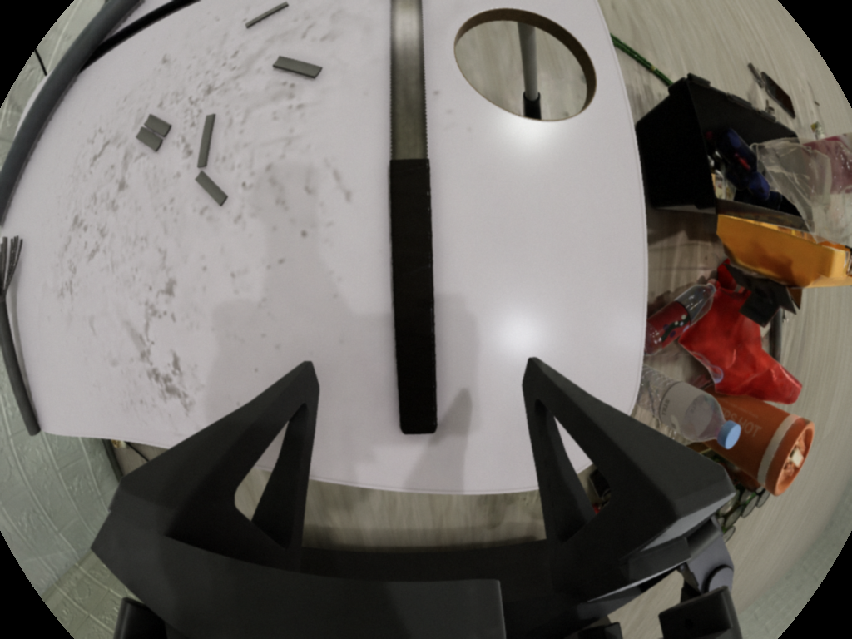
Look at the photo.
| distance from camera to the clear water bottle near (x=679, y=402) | 30 cm. |
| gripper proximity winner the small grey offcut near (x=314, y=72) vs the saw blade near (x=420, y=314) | The saw blade. |
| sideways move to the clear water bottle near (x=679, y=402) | Right 31 cm. |
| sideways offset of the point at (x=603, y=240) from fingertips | Right 9 cm. |
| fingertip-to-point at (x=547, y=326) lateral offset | Right 6 cm. |
